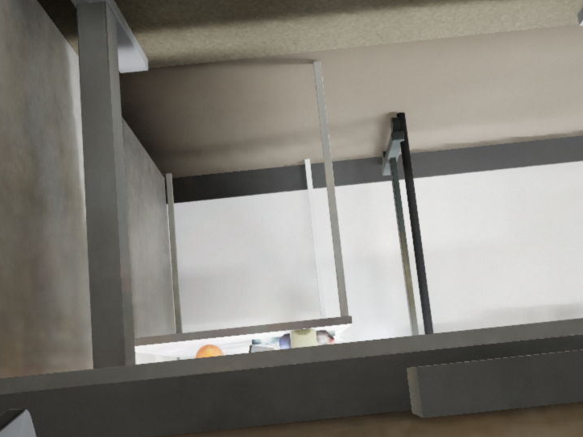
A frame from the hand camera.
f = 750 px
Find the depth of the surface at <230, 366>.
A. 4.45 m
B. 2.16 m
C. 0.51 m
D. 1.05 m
D
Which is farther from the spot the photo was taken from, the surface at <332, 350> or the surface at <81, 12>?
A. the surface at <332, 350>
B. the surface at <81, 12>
B
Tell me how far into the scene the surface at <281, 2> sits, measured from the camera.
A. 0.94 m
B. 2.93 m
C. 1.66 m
C
